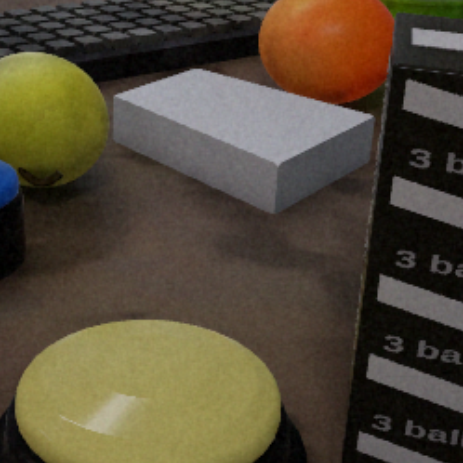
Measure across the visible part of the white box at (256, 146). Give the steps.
Real size ~ 11.8 cm
Edges: (113, 108), (351, 172)
Size in pixels = sqrt((351 - 113)**2 + (172 - 108)**2) = 246 px
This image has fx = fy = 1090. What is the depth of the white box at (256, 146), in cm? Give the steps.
Depth = focal length * real size / size in pixels = 1090 * 11.8 / 246 = 52.3 cm
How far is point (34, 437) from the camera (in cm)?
26.9
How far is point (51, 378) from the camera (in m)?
0.283
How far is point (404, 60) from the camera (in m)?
0.254
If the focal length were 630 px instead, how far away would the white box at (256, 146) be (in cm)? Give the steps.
Depth = focal length * real size / size in pixels = 630 * 11.8 / 246 = 30.2 cm
